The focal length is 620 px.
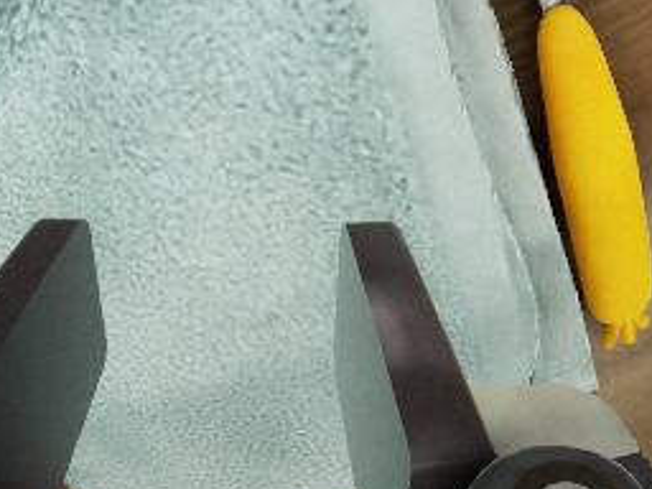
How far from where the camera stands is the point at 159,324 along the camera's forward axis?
15.1 cm

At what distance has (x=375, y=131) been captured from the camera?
0.392ft

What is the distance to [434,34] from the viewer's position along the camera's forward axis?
0.349 feet

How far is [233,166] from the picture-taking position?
0.417 feet

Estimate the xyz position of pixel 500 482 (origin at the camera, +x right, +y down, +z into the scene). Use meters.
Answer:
(0.010, 0.014, 0.034)

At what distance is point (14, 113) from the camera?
119 mm

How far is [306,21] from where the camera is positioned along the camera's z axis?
0.107 meters

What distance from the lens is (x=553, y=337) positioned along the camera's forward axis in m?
0.161

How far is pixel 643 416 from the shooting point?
0.207m

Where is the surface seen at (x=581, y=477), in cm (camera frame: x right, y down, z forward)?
(1.5, 1.4, 3.4)

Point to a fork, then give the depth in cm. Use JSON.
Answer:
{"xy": [607, 243], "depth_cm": 14.8}
